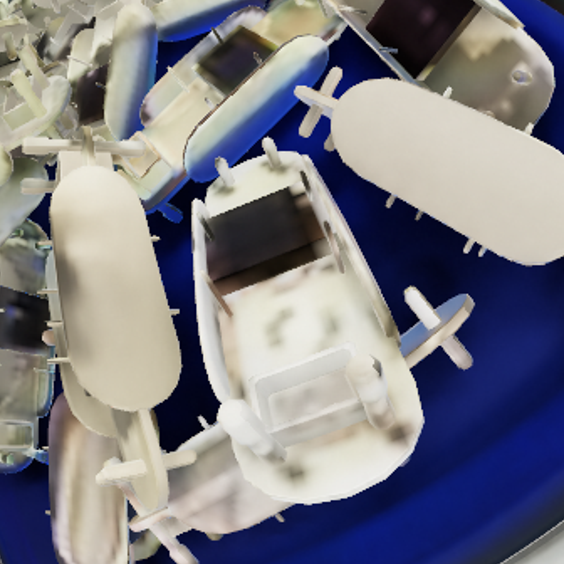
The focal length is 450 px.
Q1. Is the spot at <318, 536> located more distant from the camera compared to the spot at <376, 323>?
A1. yes

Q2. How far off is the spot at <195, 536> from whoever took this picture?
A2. roughly 11.5 cm

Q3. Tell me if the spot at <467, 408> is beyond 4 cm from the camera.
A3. yes

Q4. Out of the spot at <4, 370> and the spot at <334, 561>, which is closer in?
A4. the spot at <334, 561>

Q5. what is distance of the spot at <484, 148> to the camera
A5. roughly 7.1 cm

